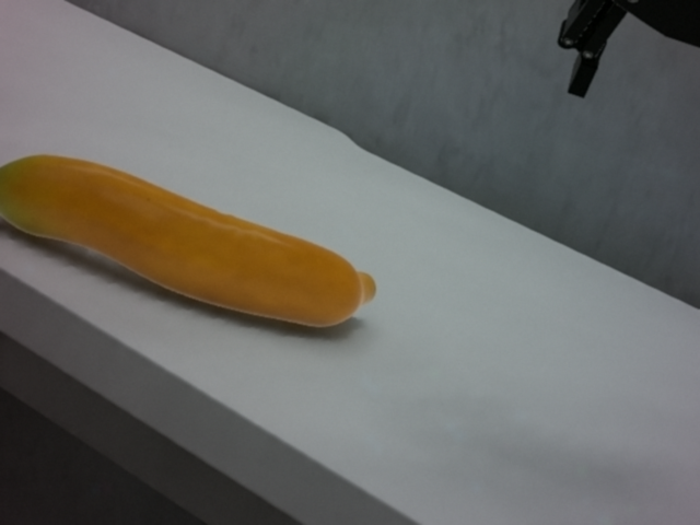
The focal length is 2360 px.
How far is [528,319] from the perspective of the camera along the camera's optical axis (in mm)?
1232

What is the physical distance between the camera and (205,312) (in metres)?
1.02

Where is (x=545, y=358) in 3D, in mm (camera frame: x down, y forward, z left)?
(47, 1153, -95)

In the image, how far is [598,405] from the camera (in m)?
1.09

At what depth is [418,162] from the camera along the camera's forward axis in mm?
1638

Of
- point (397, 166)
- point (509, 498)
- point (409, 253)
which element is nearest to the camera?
point (509, 498)

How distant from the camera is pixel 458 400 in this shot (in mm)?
1012

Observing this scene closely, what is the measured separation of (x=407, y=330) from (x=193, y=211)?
0.14m

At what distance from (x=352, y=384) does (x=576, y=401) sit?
0.15 meters

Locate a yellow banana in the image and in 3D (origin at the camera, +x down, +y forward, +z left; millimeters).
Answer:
(226, 263), at (0, 1013, 53)

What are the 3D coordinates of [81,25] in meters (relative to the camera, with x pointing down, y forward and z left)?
(-0.177, 1.765, 0.201)

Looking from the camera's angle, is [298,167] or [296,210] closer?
[296,210]

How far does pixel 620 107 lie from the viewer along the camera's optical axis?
152.8cm

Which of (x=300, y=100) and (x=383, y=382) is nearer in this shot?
(x=383, y=382)

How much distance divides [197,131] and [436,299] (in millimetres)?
314

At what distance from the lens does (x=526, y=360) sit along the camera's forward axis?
3.722 feet

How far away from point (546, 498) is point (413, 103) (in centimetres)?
76.5

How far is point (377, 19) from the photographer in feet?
5.49
